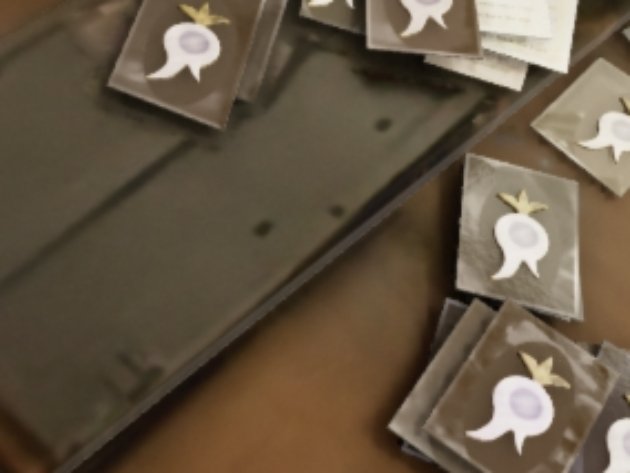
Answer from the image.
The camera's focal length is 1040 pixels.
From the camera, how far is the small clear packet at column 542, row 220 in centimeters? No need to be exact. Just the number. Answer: 36
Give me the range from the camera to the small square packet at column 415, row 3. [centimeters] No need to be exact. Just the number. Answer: 37
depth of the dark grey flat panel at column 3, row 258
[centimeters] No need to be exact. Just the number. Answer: 30
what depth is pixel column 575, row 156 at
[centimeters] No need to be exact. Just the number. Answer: 39
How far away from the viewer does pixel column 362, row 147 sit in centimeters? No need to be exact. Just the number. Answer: 35
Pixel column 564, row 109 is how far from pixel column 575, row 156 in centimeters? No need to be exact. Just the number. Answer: 2
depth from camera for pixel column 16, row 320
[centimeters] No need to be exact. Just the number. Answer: 29
